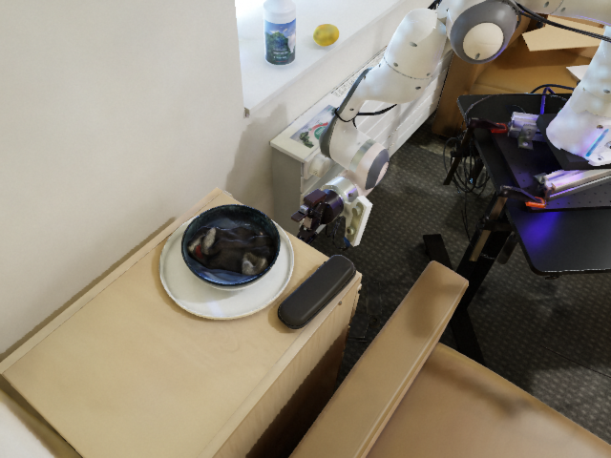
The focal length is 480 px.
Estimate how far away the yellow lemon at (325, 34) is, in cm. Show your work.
True span ≈ 7.4 cm
Opposite edges: (313, 34), (338, 34)
Apparent span = 338 − 313 = 25 px
Depth = focal length × true span ÷ apparent span = 480 × 7.4 ÷ 25 = 142.1 cm
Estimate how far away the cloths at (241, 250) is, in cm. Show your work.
True span ≈ 16.2 cm
Opposite edges: (188, 242), (272, 255)
Apparent span = √((272 − 188)² + (255 − 242)²) = 85 px
Depth = focal length × true span ÷ apparent span = 480 × 16.2 ÷ 85 = 91.5 cm
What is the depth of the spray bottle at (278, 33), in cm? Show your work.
True span ≈ 8.5 cm
Opposite edges: (263, 33), (295, 33)
Apparent span = 295 − 263 = 32 px
Depth = focal length × true span ÷ apparent span = 480 × 8.5 ÷ 32 = 127.5 cm
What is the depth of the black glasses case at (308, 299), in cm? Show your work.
True span ≈ 17.7 cm
Opposite edges: (283, 324), (349, 260)
Apparent span = √((349 − 283)² + (324 − 260)²) = 92 px
Depth = focal length × true span ÷ apparent span = 480 × 17.7 ÷ 92 = 92.3 cm
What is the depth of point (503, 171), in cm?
117.2
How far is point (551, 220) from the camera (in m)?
1.076
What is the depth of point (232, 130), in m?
1.232
